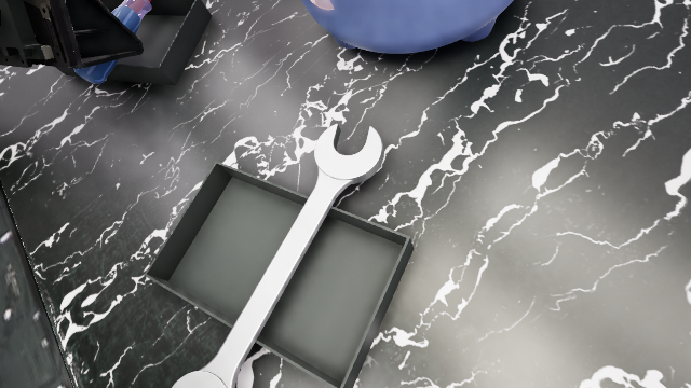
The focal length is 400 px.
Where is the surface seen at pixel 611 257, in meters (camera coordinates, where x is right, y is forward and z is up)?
(0.156, 0.232, -0.037)

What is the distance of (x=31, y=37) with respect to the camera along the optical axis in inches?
11.24

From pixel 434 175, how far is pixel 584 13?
0.577 ft

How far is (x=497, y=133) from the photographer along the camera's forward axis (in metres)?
0.28

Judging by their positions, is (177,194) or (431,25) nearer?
(431,25)

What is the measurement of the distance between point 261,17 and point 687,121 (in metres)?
0.36

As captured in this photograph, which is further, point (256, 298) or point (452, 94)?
point (452, 94)

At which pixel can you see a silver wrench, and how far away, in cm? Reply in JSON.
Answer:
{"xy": [284, 263], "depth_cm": 24.7}

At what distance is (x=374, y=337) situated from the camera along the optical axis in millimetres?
242

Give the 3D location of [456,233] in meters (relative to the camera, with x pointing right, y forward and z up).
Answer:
(0.073, 0.260, -0.026)

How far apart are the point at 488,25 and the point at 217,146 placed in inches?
9.44

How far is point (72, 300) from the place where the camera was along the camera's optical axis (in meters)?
0.31

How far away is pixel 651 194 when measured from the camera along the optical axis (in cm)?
24.0

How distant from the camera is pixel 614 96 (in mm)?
271

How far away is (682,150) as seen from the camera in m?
0.25

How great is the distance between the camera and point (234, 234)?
0.30 metres

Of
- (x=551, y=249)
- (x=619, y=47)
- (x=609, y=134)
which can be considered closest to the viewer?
(x=551, y=249)

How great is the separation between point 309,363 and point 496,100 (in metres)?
0.23
